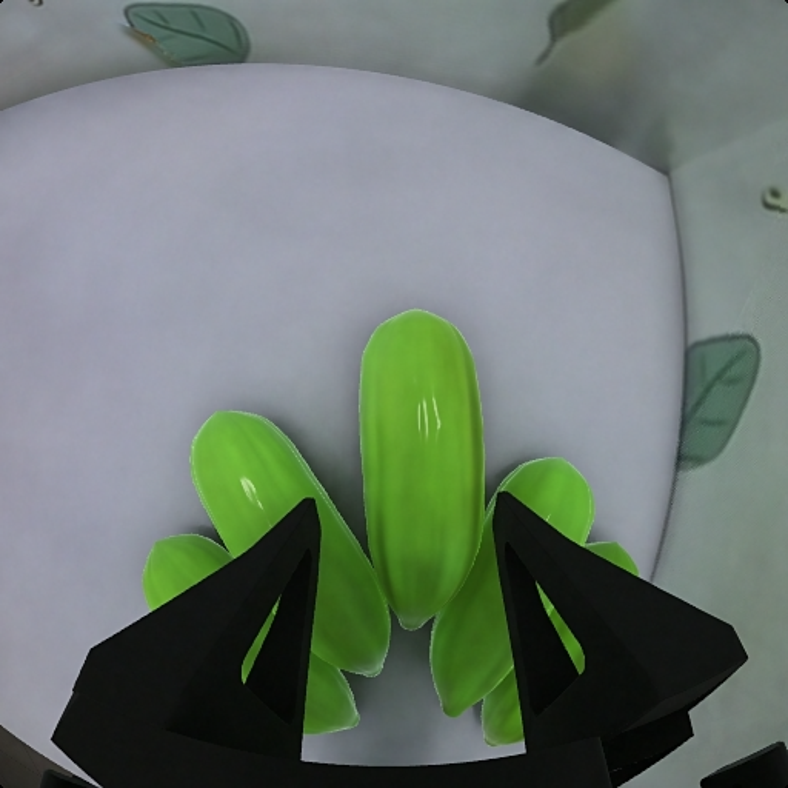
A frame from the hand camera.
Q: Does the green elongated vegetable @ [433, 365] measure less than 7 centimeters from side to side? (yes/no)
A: Yes.
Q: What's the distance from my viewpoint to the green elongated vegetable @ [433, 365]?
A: 12.9 centimeters.
